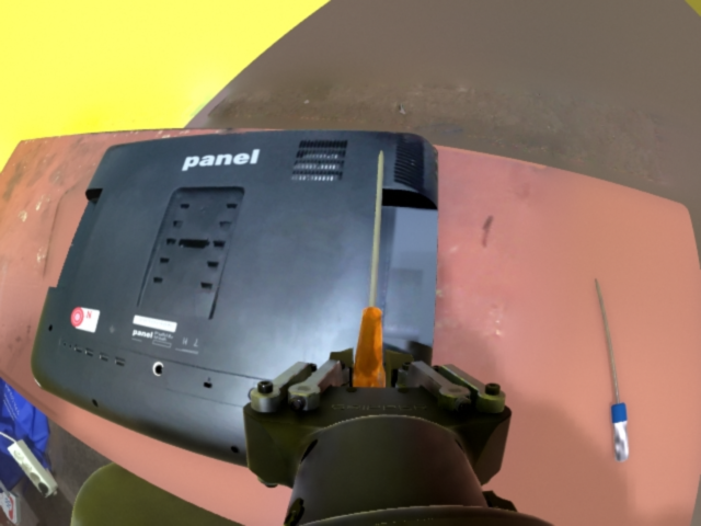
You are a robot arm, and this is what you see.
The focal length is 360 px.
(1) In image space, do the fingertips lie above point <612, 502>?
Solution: Yes.
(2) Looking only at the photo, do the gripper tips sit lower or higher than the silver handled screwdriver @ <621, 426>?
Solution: In the photo, the gripper tips appear higher than the silver handled screwdriver @ <621, 426>.
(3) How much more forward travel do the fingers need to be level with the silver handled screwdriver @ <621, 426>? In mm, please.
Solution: Around 14mm forward.
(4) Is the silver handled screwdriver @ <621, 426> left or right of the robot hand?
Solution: That's right.
